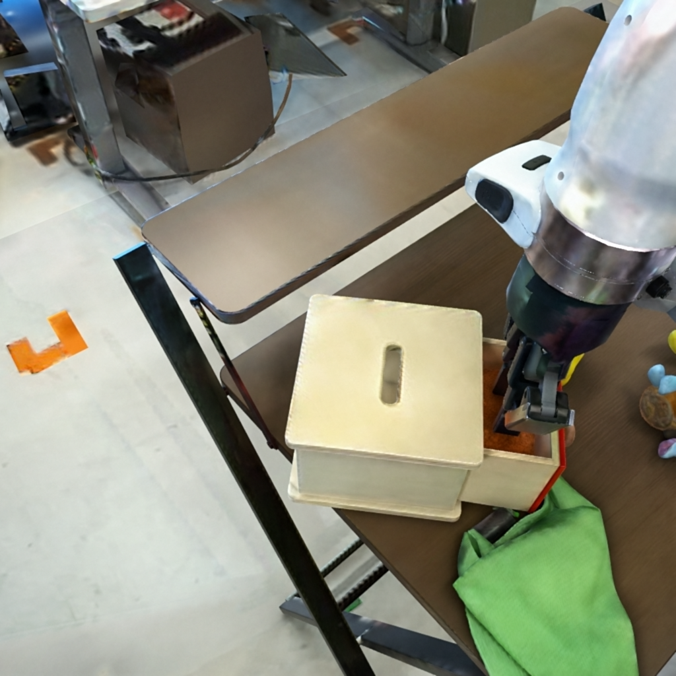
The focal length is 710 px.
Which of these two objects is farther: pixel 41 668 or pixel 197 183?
pixel 197 183

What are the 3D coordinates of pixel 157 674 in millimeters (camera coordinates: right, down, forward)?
(-299, 557, 1181)

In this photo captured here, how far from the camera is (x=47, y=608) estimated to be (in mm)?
1245

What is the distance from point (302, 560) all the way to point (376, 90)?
5.880 ft

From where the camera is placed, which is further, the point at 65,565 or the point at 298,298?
the point at 298,298

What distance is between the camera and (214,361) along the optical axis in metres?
1.58

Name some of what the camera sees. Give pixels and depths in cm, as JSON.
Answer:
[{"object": "wooden box", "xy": [387, 373], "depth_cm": 67.8}, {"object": "green cloth", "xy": [529, 591], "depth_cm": 55.5}]

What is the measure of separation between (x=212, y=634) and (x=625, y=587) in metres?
0.84

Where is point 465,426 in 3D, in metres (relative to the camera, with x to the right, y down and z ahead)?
(0.098, 0.068, 0.544)

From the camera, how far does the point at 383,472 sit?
56.7 centimetres

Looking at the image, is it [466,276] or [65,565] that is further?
[65,565]

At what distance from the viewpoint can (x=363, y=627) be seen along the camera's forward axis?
2.836 ft

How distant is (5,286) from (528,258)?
5.165ft

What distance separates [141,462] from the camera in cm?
142.3

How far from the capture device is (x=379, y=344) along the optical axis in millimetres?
590

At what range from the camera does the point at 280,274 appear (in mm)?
615

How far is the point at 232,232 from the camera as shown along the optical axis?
25.53 inches

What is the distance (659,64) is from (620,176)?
58 mm
